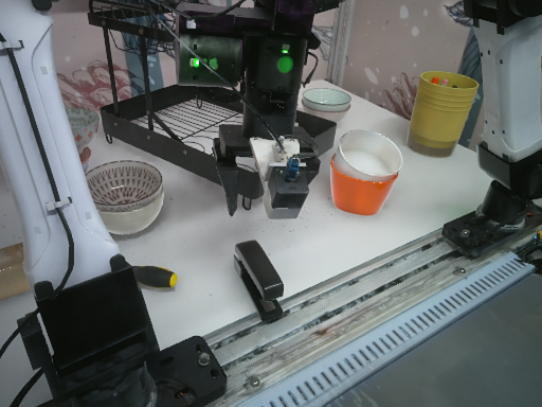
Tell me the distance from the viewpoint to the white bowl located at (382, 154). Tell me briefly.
Depth: 709 mm.

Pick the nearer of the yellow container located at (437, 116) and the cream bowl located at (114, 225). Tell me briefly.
That would be the cream bowl.

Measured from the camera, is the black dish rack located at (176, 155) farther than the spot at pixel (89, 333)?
yep

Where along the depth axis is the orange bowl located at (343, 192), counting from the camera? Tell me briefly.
The orange bowl located at (343, 192) sits about 667 mm away.

